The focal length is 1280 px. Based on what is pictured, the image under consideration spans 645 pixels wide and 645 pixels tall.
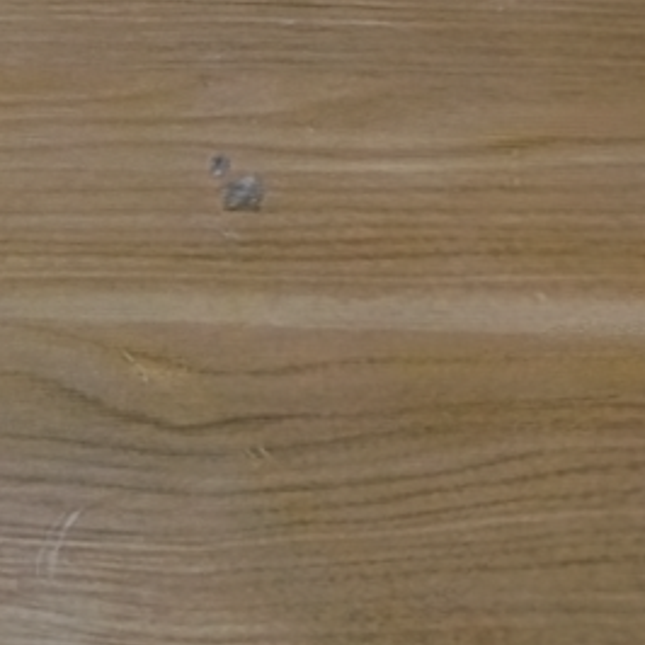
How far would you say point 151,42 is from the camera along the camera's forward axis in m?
0.438

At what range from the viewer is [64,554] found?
36.7cm

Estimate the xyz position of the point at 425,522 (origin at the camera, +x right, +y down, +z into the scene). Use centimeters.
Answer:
(2.9, 5.7, 38.2)

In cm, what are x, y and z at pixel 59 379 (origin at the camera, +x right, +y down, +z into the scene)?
(-8.0, 1.7, 38.7)

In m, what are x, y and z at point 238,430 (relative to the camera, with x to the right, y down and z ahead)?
(-0.025, 0.032, 0.386)

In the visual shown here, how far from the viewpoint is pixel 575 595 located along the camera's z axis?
378mm

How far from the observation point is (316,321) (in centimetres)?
40.3

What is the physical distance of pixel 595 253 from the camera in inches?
16.63

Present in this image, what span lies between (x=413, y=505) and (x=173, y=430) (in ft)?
0.242

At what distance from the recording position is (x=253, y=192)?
1.374 feet

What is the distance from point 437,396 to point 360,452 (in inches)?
1.19

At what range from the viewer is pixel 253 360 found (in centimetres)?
39.6

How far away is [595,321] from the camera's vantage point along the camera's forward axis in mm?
413

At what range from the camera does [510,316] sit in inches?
16.16

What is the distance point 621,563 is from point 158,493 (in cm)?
13.4
